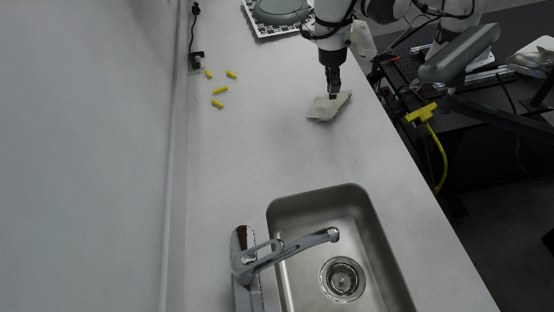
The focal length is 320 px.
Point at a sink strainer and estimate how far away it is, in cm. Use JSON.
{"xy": [345, 277], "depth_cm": 85.3}
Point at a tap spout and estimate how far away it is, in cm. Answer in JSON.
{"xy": [328, 234], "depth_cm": 59.2}
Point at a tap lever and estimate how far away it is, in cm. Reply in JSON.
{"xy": [248, 259], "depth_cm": 62.7}
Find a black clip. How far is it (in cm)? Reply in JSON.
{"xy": [195, 9], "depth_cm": 147.4}
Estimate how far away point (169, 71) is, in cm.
101.3
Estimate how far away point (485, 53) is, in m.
1.086
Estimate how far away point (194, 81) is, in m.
1.185
